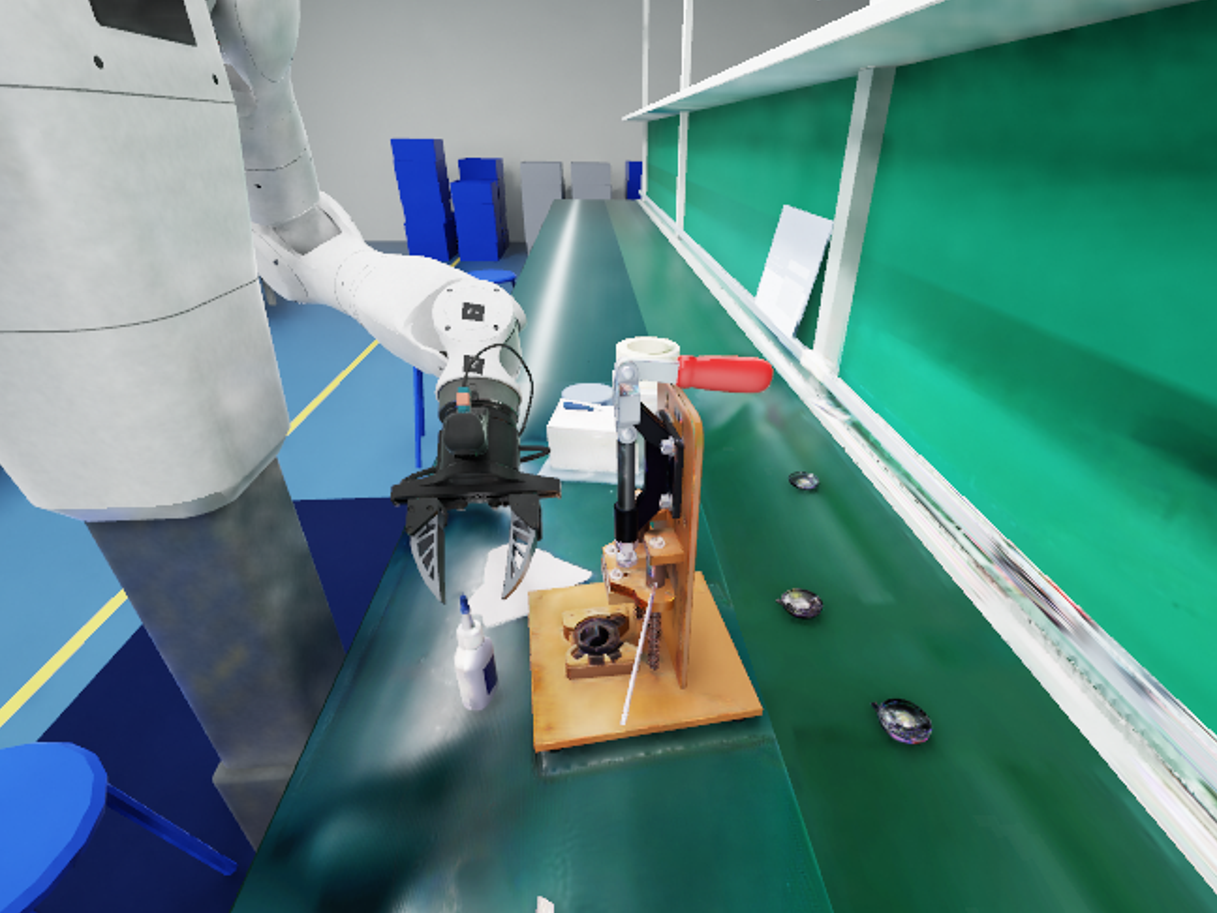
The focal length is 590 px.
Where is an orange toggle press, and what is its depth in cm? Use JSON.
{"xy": [575, 694], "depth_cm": 48.9}
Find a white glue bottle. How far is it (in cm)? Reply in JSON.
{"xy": [476, 675], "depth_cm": 47.7}
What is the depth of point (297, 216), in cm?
66.0
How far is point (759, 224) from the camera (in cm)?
158.0
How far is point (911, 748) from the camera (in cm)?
47.6
